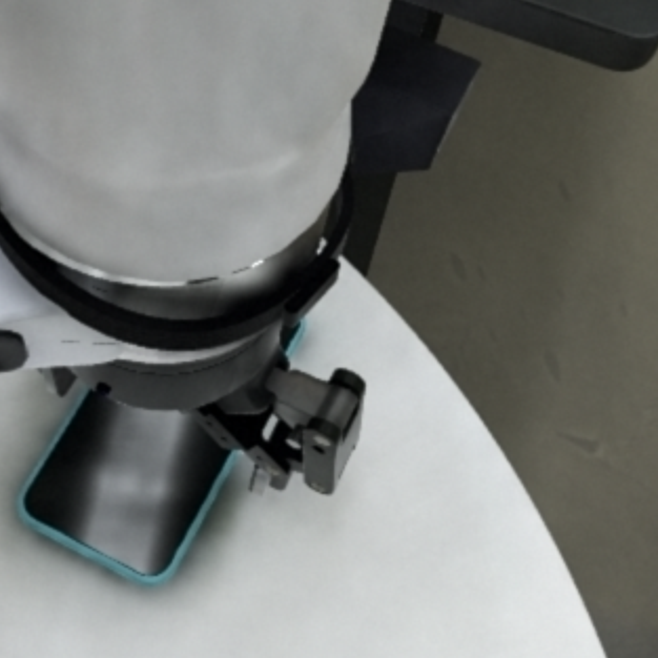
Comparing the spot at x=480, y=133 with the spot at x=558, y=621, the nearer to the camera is the spot at x=558, y=621.
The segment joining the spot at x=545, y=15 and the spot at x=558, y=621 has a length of 26.3 centimeters.
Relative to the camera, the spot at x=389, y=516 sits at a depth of 48.0 centimeters.
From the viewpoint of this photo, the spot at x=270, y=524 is 47.1 centimeters away.
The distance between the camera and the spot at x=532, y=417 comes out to 131.7 centimeters.
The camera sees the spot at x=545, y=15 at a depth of 49.9 centimeters.
